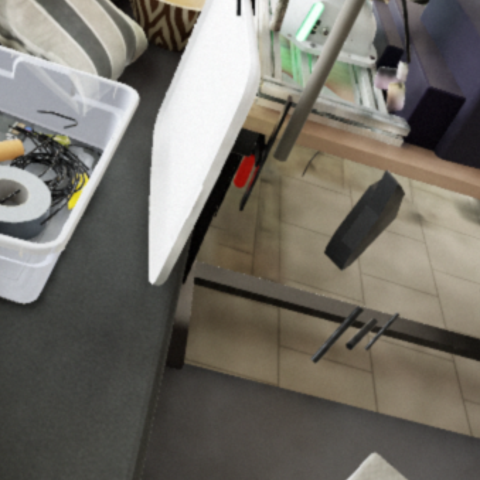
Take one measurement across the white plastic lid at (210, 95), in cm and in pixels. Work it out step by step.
Physical size ≈ 44.5 cm
Endpoints: (148, 244), (250, 0)
Size in pixels = √((250 − 148)² + (244 − 0)²) = 264 px
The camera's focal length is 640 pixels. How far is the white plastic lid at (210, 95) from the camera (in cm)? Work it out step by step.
Depth = focal length × physical size / size in pixels = 640 × 44.5 / 264 = 107.9 cm
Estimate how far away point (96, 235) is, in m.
1.21
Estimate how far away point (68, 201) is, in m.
1.20
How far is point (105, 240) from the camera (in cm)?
120.8
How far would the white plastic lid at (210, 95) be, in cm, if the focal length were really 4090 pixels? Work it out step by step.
Depth = focal length × physical size / size in pixels = 4090 × 44.5 / 264 = 689.4 cm
